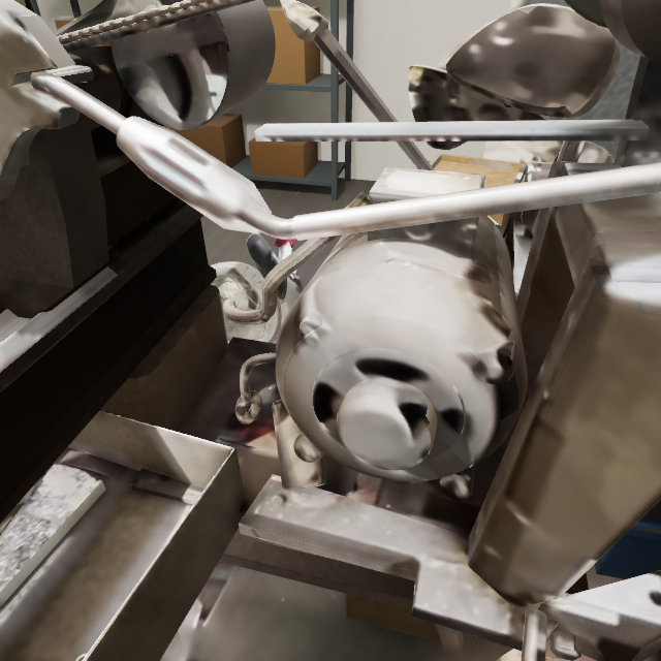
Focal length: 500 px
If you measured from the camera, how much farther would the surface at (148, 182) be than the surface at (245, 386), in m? 0.06 metres
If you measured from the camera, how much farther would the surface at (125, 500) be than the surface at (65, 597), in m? 0.07 metres
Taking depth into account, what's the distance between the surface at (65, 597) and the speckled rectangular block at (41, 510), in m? 0.08 metres
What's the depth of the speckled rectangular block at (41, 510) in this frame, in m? 0.44 metres
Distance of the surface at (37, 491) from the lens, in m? 0.45 metres
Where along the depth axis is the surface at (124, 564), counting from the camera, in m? 0.41 metres
